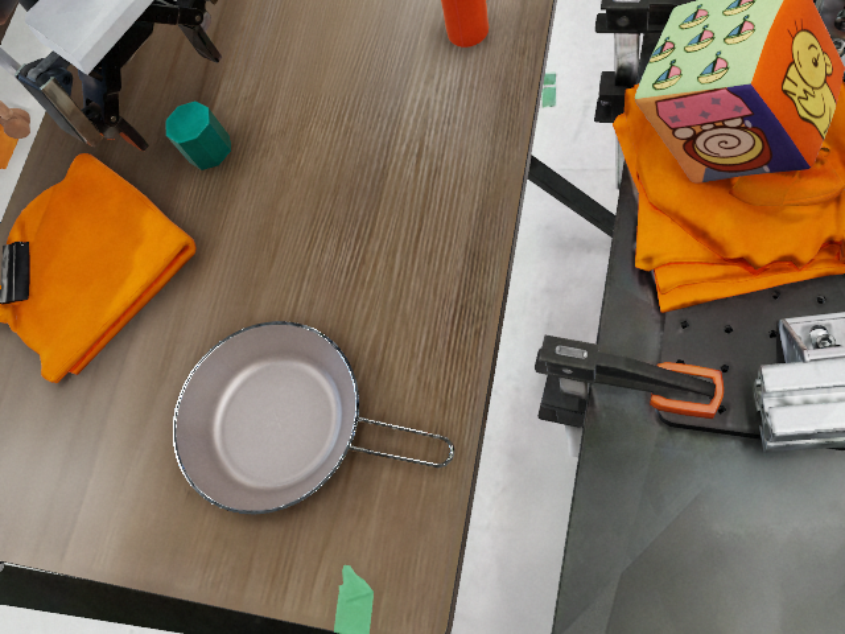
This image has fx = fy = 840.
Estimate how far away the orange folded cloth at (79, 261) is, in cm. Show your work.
True size ~ 14.9 cm
Edge pixels: (12, 331), (145, 195)
Size in pixels = sqrt((145 - 12)**2 + (331 - 195)**2) = 190 px
Depth = focal length * true size / size in pixels = 840 * 14.9 / 190 = 65.9 cm
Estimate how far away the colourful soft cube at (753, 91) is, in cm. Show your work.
True size ~ 11.6 cm
Edge pixels: (636, 91), (839, 91)
Size in pixels = 839 - 636 = 203 px
Depth = focal length * true size / size in pixels = 840 * 11.6 / 203 = 48.0 cm
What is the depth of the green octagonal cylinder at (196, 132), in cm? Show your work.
True size ~ 5.4 cm
Edge pixels: (175, 108), (221, 161)
Size in pixels = sqrt((221 - 175)**2 + (161 - 108)**2) = 70 px
Depth = focal length * true size / size in pixels = 840 * 5.4 / 70 = 64.8 cm
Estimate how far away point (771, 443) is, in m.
0.461
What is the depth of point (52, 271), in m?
0.677
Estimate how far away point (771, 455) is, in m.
0.486
